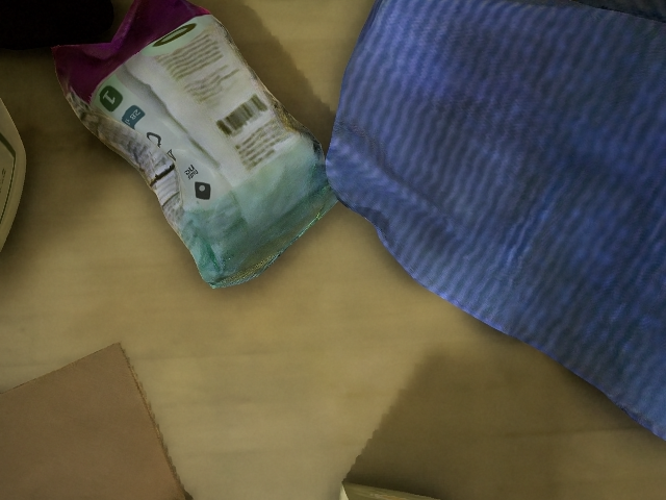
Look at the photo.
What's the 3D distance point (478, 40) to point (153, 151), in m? 0.167 meters
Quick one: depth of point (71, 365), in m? 0.366 meters
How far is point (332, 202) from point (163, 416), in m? 0.130 meters
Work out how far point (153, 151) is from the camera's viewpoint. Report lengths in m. 0.366 meters
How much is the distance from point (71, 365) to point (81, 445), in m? 0.038 meters
